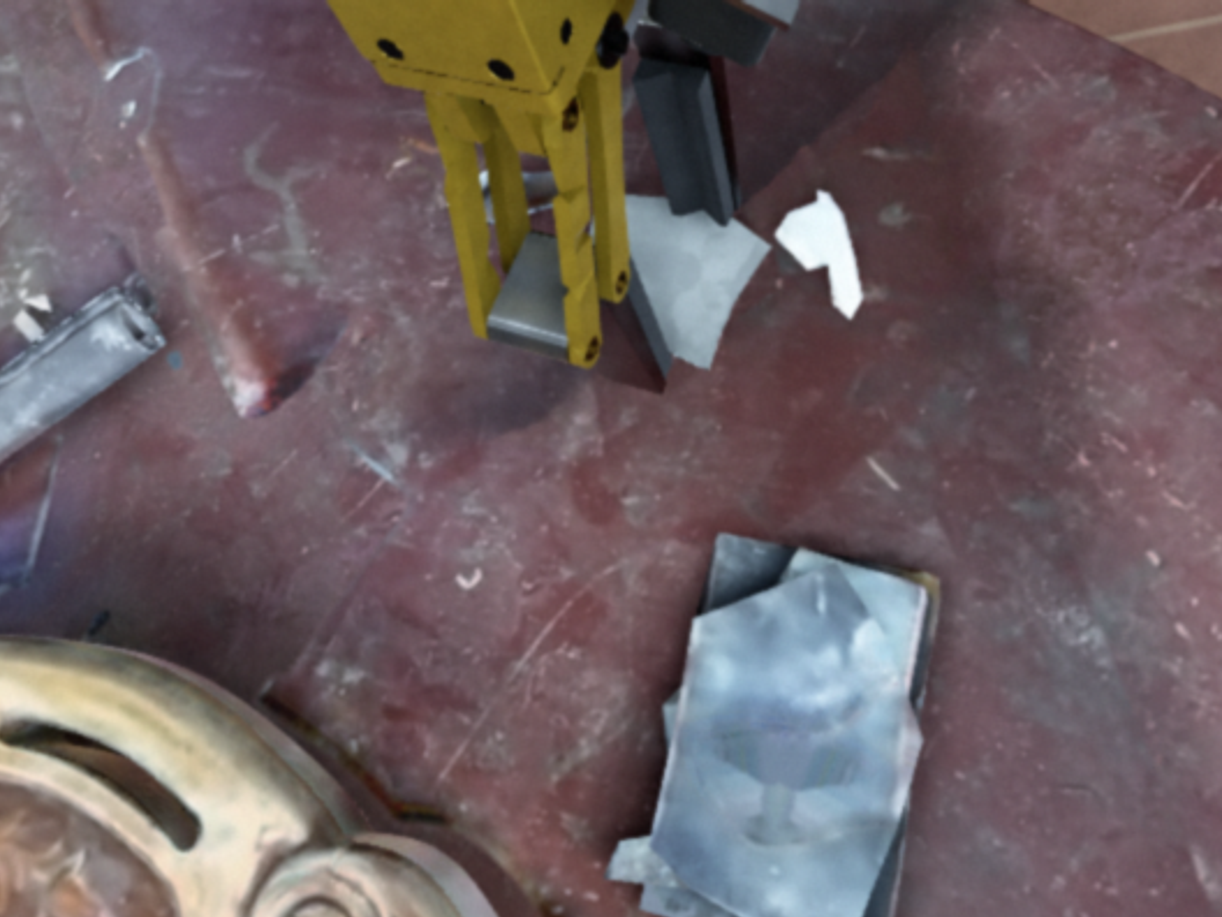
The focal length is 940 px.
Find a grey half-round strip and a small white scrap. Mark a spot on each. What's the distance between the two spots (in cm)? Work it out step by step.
Grey half-round strip: pixel (10, 399), depth ≈ 37.3 cm
Small white scrap: pixel (808, 244), depth ≈ 34.7 cm
Gap across the image ≈ 31.7 cm
Depth gap = 37.3 - 34.7 = 2.6 cm
Total distance = sqrt(gap across the image^2 + depth gap^2) = sqrt(31.7^2 + 2.6^2) = 31.8 cm
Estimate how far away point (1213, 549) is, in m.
0.284
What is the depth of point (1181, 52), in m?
1.223
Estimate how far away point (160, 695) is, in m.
0.273
